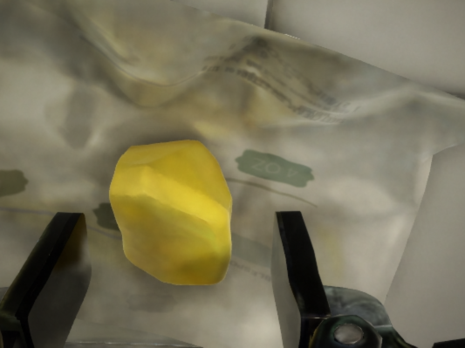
The lateral correction needed for the spot at pixel (43,217) is to the left.
The gripper's remaining advance to be level with the spot at pixel (454,23) is 2.7 cm.
Along the tool axis, the spot at pixel (43,217) sits beyond the tool tip by 2.0 cm.
In the plane normal to the approach direction, the tool must move to align with the spot at pixel (105,179) by 2.5 cm left and 0.2 cm up.
